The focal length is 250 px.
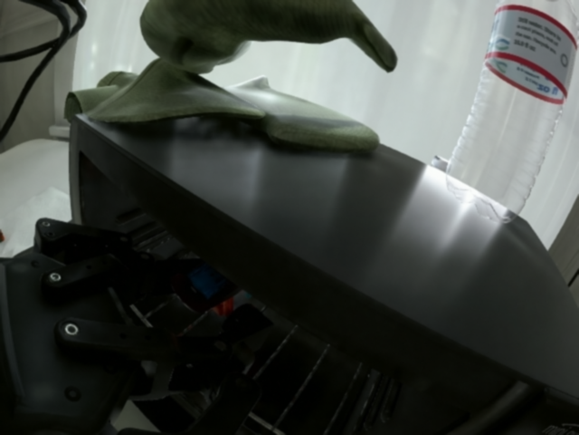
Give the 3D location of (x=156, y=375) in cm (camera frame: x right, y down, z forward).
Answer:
(-4.7, 5.6, 7.0)

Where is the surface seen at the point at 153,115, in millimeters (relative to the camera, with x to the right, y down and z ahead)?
(-68, -51, 108)

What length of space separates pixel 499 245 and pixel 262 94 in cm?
20.4

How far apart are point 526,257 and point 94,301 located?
0.21 meters

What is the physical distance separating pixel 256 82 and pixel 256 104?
91 mm

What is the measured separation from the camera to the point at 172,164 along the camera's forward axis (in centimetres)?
9.0

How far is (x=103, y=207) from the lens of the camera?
0.17 metres

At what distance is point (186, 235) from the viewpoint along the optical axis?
81mm

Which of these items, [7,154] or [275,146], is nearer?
[275,146]

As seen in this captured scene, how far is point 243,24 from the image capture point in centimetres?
8.3

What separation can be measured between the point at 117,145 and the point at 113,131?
2.4cm

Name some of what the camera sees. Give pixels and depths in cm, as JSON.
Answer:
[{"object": "green towel", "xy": [170, 34], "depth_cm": 7.4}, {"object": "water bottle", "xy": [480, 155], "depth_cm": 11.6}, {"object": "oven wire rack", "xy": [302, 387], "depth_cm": 13.5}]

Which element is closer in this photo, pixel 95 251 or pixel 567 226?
pixel 95 251

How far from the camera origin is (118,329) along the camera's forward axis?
0.211 ft

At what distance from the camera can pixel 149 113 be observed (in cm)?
10.9

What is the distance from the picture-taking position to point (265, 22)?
0.283 ft

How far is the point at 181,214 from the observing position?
0.08 m
